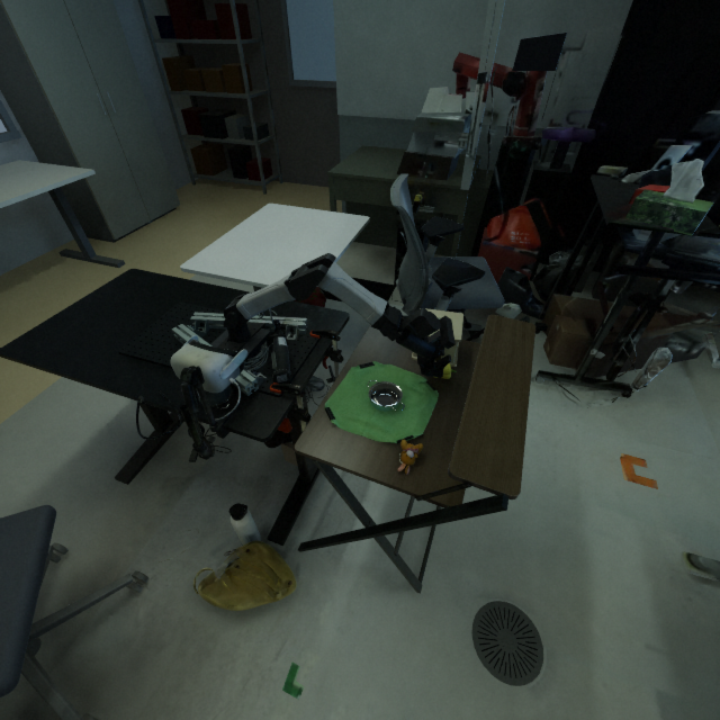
Along the camera's viewing axis, the headset seen at (228, 367) is 96.1 cm out.
The range from the camera to the green cloth seen at (360, 416) is 106.3 cm.
The camera is separated from pixel (271, 681) by 117.7 cm.
